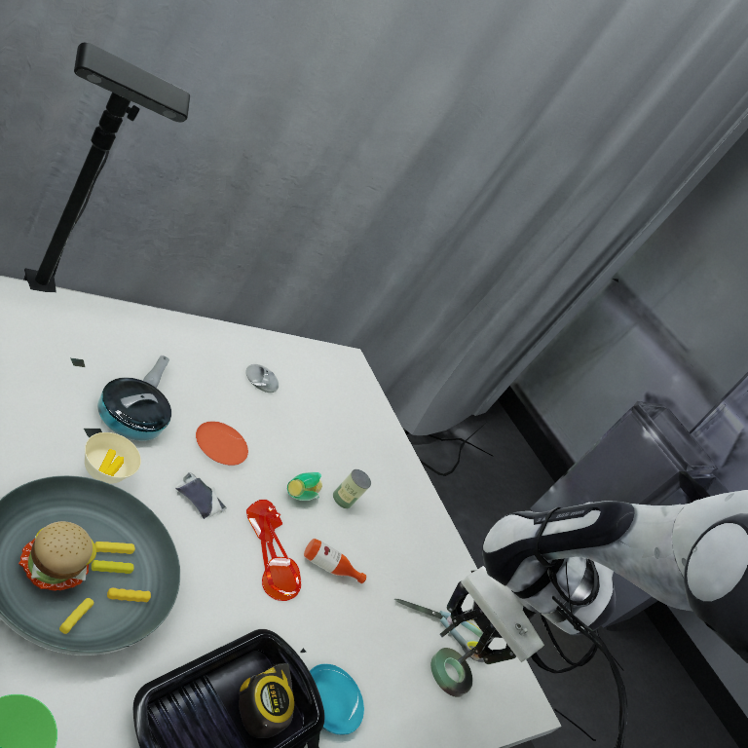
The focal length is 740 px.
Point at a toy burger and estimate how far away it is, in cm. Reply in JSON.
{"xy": [60, 549], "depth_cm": 86.3}
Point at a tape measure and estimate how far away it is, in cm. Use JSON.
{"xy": [276, 707], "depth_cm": 91.9}
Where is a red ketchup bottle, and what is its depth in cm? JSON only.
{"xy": [339, 566], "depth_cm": 118.0}
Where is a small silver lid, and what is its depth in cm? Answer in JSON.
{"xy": [266, 378], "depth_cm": 143.8}
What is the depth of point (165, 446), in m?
1.178
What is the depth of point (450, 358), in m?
2.830
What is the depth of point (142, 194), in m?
1.703
